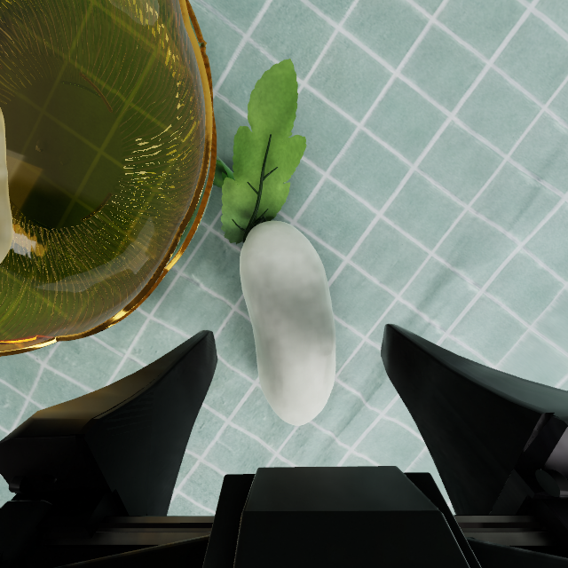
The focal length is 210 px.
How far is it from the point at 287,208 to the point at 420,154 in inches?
3.83

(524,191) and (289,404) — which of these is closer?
(289,404)

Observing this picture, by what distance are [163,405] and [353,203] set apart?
154 mm

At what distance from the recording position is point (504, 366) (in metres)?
0.158

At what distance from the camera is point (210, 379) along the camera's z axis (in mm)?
109

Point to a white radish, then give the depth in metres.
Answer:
(292, 273), 0.102 metres

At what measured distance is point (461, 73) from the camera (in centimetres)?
13.8

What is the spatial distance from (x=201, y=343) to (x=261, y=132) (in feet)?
0.334

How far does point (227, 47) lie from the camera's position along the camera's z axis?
139 millimetres

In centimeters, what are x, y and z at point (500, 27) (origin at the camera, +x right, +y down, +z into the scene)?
(14.0, -16.6, 13.6)

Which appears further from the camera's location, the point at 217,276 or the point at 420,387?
the point at 217,276

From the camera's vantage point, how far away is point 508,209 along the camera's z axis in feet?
0.471

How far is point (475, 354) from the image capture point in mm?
159

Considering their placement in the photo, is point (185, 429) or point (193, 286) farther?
point (193, 286)

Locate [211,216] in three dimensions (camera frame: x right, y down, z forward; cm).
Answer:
(-5.2, -4.9, 15.1)

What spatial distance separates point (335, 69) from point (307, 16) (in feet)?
0.119

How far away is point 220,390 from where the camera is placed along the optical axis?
166 mm

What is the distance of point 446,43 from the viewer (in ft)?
0.450
